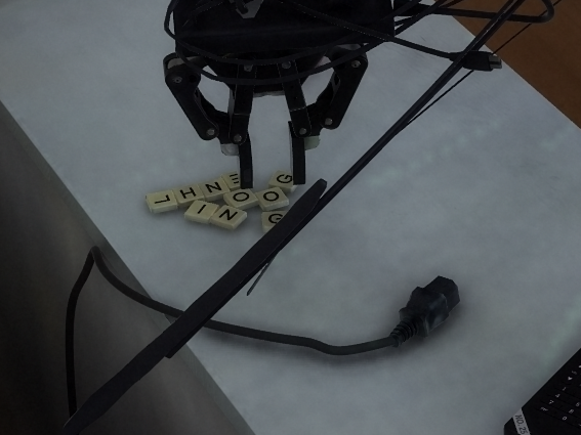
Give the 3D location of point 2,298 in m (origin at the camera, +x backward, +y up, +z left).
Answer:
(-1.962, -0.069, 0.245)

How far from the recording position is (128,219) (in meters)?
1.60

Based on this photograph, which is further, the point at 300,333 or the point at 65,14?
the point at 65,14

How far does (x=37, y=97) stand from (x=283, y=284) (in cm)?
30.5

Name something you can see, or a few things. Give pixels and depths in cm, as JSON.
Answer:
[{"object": "black power cable", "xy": [442, 297], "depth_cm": 148.5}]

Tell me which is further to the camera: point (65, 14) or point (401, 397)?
point (65, 14)

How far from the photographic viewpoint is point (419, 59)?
1.76m

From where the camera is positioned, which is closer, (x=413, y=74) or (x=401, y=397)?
(x=401, y=397)

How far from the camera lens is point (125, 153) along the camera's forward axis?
1671mm

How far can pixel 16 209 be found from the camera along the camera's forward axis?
5.980 ft

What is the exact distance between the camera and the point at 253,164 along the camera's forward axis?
65.05 inches

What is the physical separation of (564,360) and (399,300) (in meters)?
0.12

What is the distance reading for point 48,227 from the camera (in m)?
1.75

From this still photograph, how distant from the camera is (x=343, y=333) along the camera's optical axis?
1491 mm

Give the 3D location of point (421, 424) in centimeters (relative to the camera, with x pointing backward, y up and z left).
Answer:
(-141.5, -12.7, -8.1)

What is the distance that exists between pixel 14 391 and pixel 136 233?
0.48 m

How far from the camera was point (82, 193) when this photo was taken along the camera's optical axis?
5.351 feet

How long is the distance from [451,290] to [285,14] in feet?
0.72
